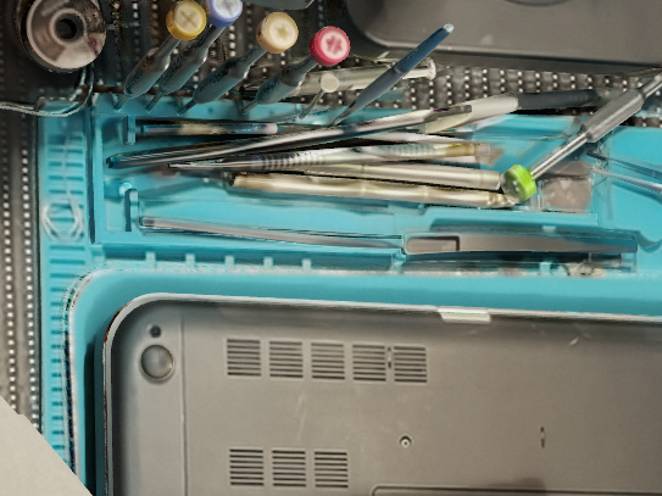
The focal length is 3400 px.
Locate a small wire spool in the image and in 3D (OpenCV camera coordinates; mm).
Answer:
[61, 44], at (-121, -92, 1527)

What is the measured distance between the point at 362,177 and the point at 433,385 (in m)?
0.107

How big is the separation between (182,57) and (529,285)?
0.737ft

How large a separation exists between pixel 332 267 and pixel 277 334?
60mm

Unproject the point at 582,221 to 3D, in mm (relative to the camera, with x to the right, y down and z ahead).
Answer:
(119, -13, 1615)

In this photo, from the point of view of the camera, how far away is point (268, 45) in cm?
144.8

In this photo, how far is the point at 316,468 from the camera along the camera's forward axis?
151.4 centimetres

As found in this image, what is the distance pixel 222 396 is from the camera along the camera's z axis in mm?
1503

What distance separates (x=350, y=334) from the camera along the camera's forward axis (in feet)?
5.031

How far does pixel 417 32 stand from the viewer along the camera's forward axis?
1588 millimetres

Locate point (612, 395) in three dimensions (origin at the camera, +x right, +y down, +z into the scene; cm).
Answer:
(13.1, 6.9, 158.1)

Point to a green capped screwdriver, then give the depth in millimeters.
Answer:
(595,126), 1611 millimeters

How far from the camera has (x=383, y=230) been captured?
1.572 metres

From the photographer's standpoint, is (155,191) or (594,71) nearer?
(155,191)

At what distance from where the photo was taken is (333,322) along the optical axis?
1531 millimetres

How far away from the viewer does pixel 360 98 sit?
1535 mm

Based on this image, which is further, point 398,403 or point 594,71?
point 594,71

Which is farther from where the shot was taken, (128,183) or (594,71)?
(594,71)

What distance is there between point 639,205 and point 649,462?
5.00 inches
